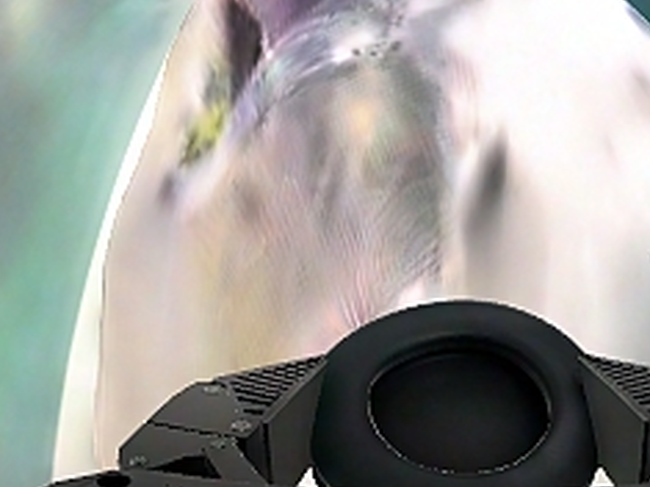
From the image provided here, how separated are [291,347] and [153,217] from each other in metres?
0.183

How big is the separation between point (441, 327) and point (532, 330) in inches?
1.21

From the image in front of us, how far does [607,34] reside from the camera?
9.19 inches

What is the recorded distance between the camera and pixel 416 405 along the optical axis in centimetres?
16.4

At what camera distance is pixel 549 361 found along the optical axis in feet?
0.487

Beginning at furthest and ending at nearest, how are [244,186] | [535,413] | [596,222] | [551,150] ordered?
1. [244,186]
2. [551,150]
3. [596,222]
4. [535,413]

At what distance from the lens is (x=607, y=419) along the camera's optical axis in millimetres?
116

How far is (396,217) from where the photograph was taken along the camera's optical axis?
0.508 metres

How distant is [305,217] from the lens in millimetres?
522

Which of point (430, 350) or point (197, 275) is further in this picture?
point (197, 275)

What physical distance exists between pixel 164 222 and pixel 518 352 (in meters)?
0.273

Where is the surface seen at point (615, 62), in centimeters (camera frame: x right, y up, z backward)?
(15.0, 9.5, -22.6)

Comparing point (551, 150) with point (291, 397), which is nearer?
point (291, 397)

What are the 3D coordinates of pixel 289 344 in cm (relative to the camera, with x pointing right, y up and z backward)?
(-3.5, -9.1, -46.4)

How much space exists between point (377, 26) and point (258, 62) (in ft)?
0.405

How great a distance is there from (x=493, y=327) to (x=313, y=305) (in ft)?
1.074

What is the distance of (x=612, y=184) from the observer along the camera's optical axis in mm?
229

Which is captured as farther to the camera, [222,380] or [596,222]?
[596,222]

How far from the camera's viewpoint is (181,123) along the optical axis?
36.8cm

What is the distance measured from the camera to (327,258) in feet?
1.644

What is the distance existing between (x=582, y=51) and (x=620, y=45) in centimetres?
2.9

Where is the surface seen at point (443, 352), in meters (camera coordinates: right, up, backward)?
(0.041, -0.040, -0.178)

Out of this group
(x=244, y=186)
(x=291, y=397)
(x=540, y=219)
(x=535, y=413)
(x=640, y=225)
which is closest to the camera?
(x=291, y=397)
